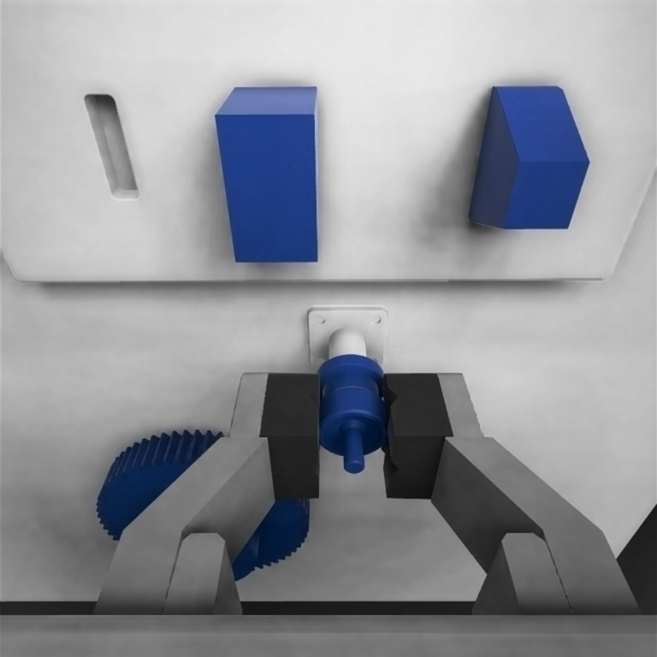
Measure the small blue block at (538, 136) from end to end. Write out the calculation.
Actual size ≈ 2.2 cm
Edge pixels: (521, 229), (548, 85)
Size in the image = √((548 − 521)² + (229 − 85)²) = 147 px
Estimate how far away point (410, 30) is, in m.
0.068
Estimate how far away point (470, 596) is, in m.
0.196
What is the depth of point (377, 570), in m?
0.182
